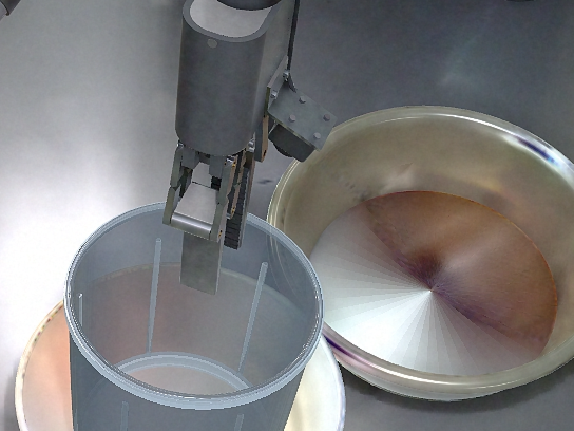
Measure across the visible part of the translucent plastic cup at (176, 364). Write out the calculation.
True size ≈ 13.5 cm
Edges: (69, 348), (299, 383)
Apparent size = √((299 - 69)² + (383 - 348)²) = 233 px
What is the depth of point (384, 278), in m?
1.532
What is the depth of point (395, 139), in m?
1.556
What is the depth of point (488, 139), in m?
1.552
